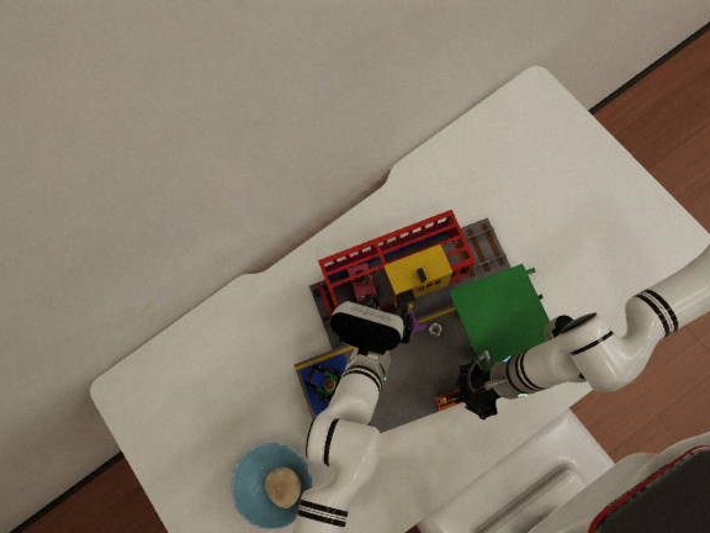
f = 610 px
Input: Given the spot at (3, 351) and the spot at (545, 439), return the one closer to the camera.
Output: The spot at (3, 351).
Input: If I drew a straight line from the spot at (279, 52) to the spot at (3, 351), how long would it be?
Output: 62.1 cm.
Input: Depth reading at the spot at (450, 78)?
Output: 114.0 cm.
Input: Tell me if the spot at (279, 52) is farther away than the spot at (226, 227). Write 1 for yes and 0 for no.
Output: 0
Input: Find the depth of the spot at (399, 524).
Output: 113.6 cm.
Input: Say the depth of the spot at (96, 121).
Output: 64.2 cm.
